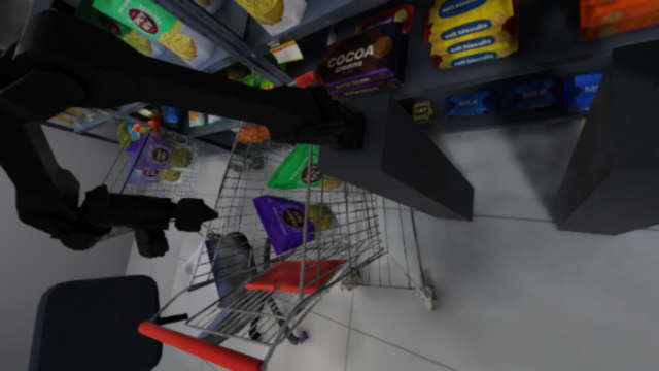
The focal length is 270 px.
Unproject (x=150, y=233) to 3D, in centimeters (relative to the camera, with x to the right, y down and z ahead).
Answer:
(-32.5, 8.7, 48.7)

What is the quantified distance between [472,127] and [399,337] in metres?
0.953

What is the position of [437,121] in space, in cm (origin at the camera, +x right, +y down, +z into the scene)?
(46.7, -27.9, 116.4)

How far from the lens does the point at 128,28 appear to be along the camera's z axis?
110.9cm

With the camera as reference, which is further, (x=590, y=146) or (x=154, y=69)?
(x=590, y=146)

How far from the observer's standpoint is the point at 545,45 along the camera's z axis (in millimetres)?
669

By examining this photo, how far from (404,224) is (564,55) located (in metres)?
0.838

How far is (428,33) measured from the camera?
0.682m

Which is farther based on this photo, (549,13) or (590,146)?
(549,13)

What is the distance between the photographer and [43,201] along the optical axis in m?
0.355

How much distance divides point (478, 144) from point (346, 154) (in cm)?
91.3

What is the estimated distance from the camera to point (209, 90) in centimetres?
31.3

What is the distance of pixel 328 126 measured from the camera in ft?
1.300

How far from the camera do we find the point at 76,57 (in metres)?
0.232

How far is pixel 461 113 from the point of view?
1.075 m

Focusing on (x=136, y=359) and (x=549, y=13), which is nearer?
(x=549, y=13)

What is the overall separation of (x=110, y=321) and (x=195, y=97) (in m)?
1.275
